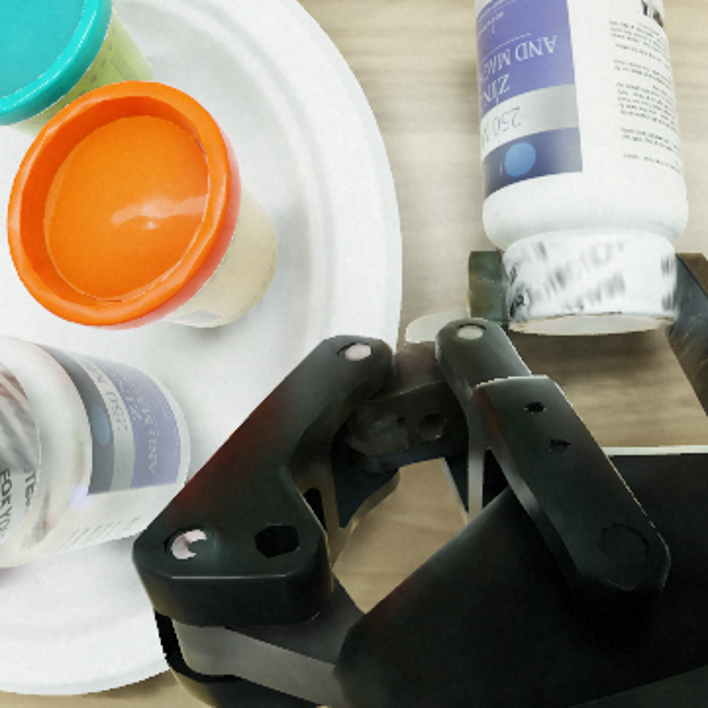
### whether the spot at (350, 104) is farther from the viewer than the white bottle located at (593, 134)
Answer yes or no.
Yes.

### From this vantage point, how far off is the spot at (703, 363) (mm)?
Somewhere near 137 millimetres.

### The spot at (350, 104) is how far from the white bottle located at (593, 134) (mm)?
62 millimetres

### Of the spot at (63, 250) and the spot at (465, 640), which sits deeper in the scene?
The spot at (63, 250) is farther.

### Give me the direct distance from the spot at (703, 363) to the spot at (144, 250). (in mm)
It's about 112 millimetres.

